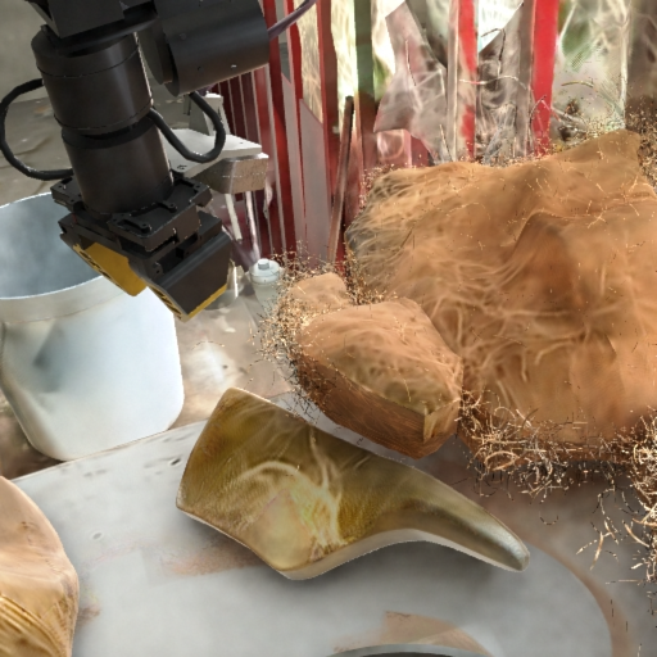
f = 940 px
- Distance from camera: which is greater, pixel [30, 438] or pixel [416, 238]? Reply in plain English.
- Comparing how far pixel [30, 438] and pixel [416, 238] are from the camera, the farther is pixel [30, 438].
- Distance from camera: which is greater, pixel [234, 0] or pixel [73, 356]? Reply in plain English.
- Comparing how far pixel [234, 0] and pixel [73, 356] are from the camera, the farther is pixel [73, 356].
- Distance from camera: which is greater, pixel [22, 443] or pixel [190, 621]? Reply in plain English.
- Comparing how far pixel [22, 443] and pixel [190, 621] are from the camera, the farther is pixel [22, 443].
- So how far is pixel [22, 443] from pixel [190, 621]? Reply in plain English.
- The 3D distance between pixel [22, 443] and pixel [190, 621] comes to 571 mm.
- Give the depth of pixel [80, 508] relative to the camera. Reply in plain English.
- From the look of it, pixel [80, 508] is 626 mm from the camera.
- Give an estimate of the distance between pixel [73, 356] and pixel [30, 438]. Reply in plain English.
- Taking depth into account, pixel [73, 356] and pixel [30, 438] are 166 mm apart.
